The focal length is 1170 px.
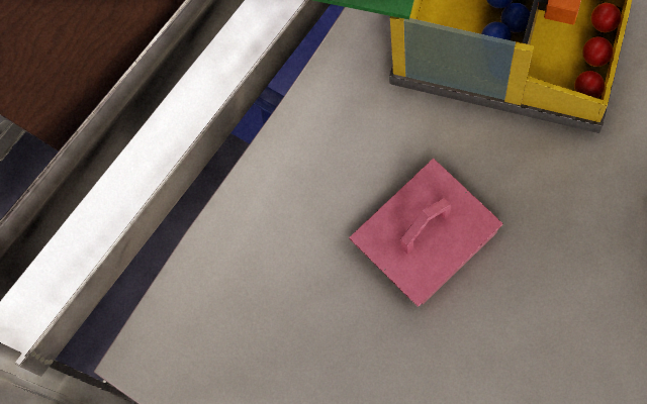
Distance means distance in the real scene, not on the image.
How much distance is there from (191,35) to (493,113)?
195 millimetres

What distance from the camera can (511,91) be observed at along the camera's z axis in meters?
0.699

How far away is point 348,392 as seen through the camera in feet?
2.257

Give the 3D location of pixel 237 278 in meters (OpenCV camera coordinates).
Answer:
(-0.053, 0.047, 0.713)

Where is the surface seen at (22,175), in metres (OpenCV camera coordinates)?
(-0.414, -0.037, 1.607)

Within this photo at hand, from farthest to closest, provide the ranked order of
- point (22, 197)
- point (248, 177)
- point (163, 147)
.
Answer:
point (248, 177)
point (163, 147)
point (22, 197)

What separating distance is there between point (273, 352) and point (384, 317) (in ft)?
0.229

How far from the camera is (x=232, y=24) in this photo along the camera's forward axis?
72.1 centimetres

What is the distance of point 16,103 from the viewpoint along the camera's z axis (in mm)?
701

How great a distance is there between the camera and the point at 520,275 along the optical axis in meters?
0.700

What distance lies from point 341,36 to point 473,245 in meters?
0.165

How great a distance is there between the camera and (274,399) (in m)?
0.690

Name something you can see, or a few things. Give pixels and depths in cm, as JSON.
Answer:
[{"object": "pink plate", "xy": [425, 217], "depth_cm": 66.8}, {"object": "red ball", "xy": [609, 12], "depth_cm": 70.5}]

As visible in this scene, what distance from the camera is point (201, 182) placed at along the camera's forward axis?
1583 mm

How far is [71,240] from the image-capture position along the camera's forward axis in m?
0.663

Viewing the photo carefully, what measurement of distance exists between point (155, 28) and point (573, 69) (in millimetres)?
256

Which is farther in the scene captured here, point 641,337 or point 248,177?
point 248,177

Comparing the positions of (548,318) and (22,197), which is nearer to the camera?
(22,197)
